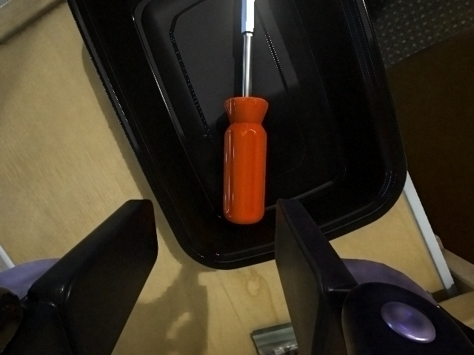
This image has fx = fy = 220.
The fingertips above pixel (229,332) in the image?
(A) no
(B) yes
B
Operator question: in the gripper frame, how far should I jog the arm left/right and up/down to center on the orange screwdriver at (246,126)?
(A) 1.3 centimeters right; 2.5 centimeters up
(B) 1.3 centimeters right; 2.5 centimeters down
A
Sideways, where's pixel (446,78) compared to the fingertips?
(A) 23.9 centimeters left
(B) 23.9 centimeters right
B
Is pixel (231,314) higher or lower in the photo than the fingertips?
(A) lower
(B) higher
A
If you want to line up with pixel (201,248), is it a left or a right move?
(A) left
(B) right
A
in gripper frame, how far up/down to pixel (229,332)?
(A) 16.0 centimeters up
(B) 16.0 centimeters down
B
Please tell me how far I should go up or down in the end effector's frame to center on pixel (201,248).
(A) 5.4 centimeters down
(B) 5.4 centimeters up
A
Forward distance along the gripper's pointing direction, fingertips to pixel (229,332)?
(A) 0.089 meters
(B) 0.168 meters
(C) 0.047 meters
A
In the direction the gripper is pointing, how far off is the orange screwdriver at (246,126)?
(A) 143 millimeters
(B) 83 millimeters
B
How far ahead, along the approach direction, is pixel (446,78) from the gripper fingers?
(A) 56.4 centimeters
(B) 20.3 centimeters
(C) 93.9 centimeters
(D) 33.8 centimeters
B
